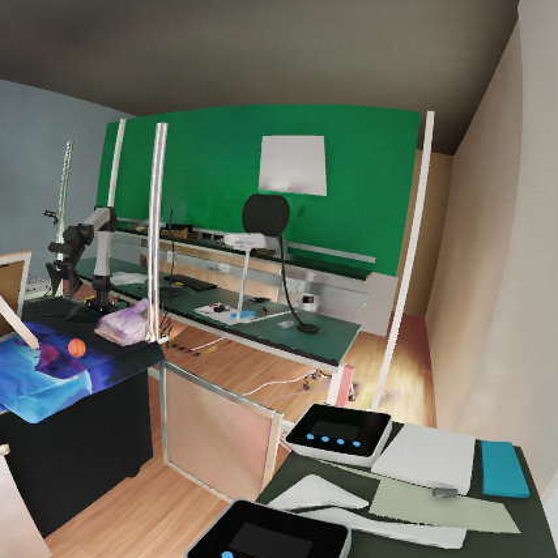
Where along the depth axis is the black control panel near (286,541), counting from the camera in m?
0.41
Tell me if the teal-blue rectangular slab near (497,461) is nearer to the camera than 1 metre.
yes
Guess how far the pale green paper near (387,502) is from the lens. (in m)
0.53
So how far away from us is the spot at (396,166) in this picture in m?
1.69
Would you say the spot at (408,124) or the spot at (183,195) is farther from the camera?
spot at (183,195)
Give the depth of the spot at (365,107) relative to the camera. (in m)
1.71
